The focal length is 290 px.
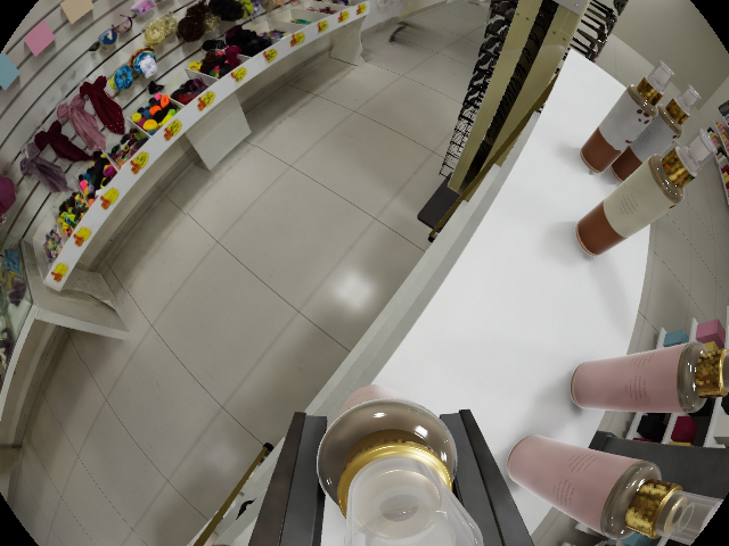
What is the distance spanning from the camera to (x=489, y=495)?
0.06m

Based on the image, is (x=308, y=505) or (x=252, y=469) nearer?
(x=308, y=505)

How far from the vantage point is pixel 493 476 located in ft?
0.22

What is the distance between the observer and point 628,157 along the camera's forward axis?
228mm

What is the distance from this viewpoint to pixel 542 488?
11.9 centimetres

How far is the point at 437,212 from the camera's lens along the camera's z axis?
4.973 feet

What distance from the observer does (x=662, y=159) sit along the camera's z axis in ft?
0.40

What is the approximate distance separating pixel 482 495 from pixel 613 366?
6.49 inches

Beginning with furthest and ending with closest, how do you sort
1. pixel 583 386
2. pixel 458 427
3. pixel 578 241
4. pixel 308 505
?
1. pixel 578 241
2. pixel 583 386
3. pixel 458 427
4. pixel 308 505

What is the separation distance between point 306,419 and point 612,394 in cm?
19.7

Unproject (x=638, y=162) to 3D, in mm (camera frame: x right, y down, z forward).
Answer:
(320, -130, 218)

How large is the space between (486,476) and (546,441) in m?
0.14

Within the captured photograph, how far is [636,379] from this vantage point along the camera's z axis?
11.8 cm

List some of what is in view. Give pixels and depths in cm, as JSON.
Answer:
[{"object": "pink spray bottle", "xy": [361, 431], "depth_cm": 7.2}]

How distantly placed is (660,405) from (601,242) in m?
0.15

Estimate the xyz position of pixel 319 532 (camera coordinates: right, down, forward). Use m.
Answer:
(-0.014, 0.079, 0.063)

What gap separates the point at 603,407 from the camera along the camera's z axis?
0.15 metres
